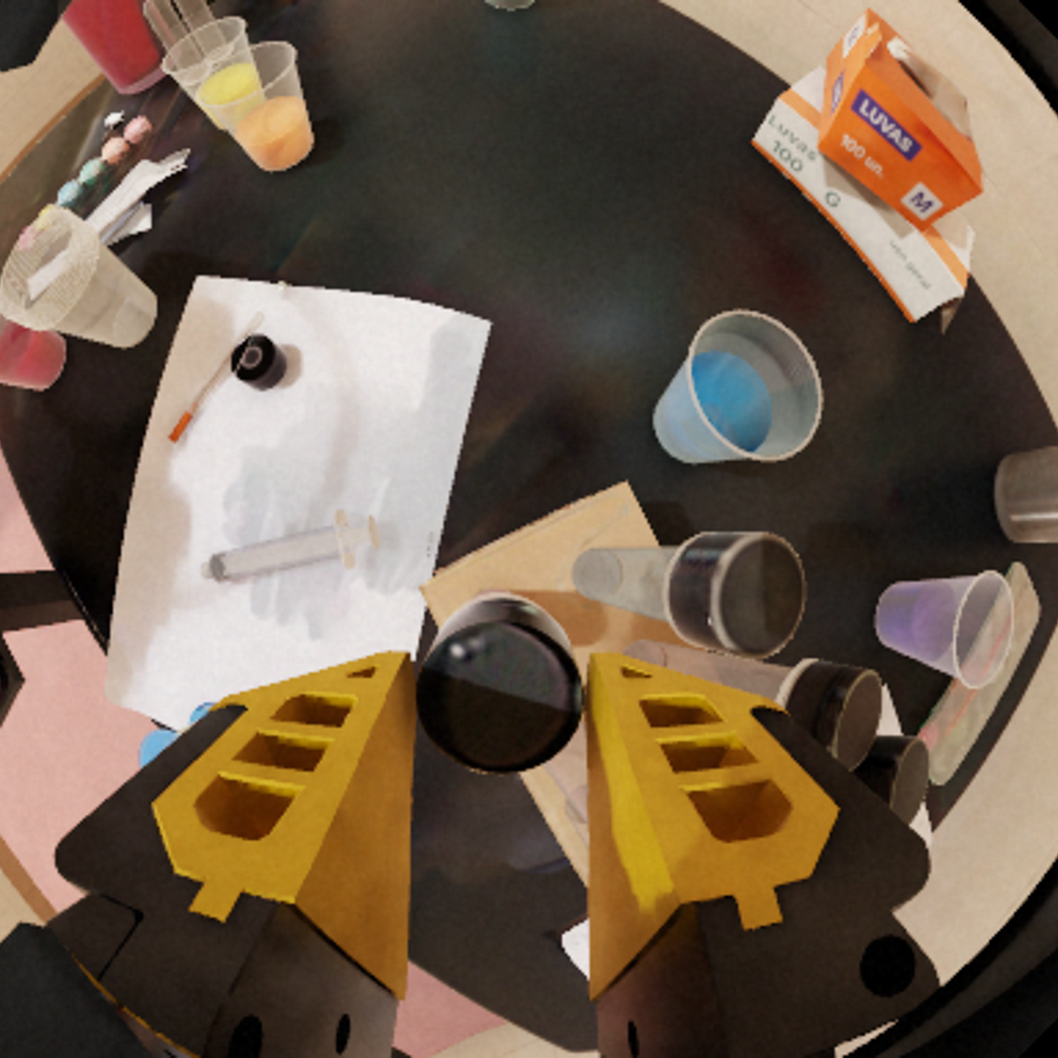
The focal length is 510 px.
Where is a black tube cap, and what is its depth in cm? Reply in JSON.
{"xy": [513, 665], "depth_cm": 8.4}
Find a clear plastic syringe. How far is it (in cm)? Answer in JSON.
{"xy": [274, 552], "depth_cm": 25.4}
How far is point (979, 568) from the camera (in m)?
0.29
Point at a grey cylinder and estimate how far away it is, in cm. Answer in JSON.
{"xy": [1026, 483], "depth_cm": 25.0}
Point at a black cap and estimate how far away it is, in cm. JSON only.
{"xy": [252, 354], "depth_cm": 25.5}
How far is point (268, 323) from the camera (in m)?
0.28
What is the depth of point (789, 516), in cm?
28.3
